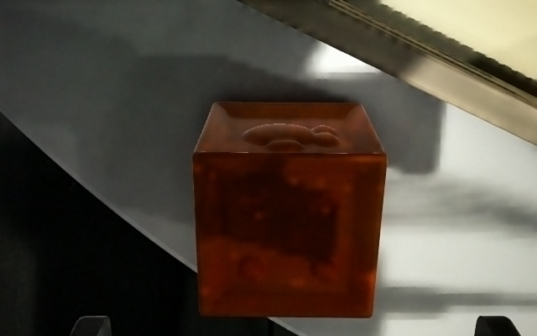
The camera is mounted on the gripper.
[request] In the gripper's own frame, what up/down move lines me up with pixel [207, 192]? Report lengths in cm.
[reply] 2.5 up
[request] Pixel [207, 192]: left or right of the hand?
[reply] left
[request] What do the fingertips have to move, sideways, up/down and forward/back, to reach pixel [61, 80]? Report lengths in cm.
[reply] 7.9 left; 4.4 up; 7.6 forward
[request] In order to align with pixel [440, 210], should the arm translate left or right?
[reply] right
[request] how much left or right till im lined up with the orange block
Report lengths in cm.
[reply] 0.7 right
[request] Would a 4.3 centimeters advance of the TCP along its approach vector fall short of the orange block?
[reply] nope
